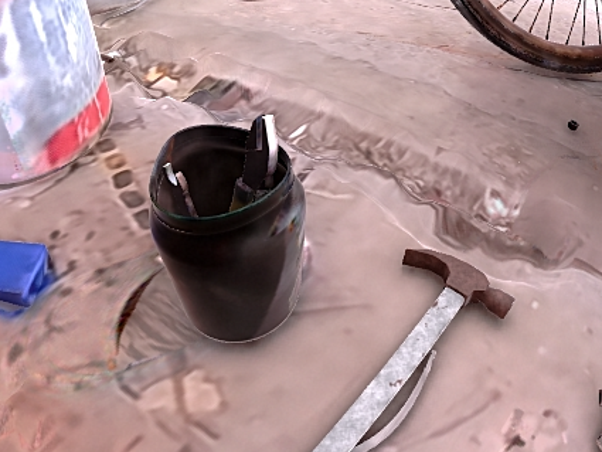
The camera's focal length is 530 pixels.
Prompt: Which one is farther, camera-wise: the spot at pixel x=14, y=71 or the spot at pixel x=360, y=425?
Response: Of the spot at pixel x=14, y=71 and the spot at pixel x=360, y=425, the more remote from the camera is the spot at pixel x=14, y=71.

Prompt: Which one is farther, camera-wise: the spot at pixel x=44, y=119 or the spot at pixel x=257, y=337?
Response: Of the spot at pixel x=44, y=119 and the spot at pixel x=257, y=337, the more remote from the camera is the spot at pixel x=44, y=119.

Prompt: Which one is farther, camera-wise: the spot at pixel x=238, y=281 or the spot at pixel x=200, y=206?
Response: Of the spot at pixel x=238, y=281 and the spot at pixel x=200, y=206, the more remote from the camera is the spot at pixel x=200, y=206.

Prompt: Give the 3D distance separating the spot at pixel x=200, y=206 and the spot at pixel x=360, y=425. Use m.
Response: The straight-line distance between the spot at pixel x=200, y=206 and the spot at pixel x=360, y=425 is 0.247 m.

